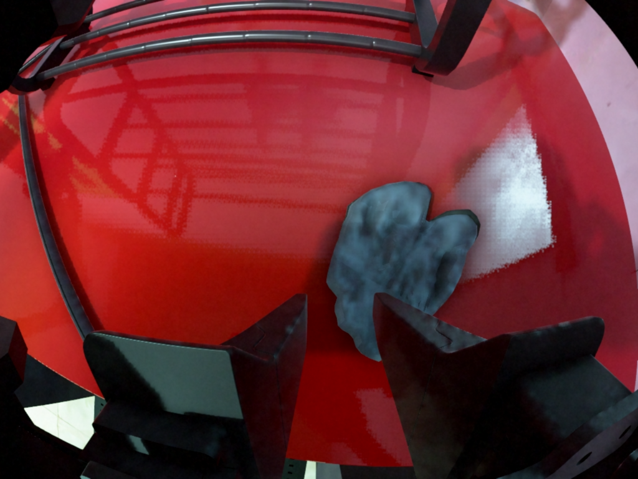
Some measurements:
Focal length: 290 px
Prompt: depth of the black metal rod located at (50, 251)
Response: about 6.0 inches

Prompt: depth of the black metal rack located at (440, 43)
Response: about 5.7 inches

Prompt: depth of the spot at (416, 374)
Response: about 2.6 inches

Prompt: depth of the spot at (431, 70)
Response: about 7.0 inches

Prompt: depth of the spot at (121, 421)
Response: about 1.3 inches

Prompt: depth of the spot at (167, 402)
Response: about 1.5 inches

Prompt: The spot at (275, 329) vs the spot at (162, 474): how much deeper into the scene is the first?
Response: about 1.6 inches

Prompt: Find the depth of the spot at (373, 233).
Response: about 6.1 inches

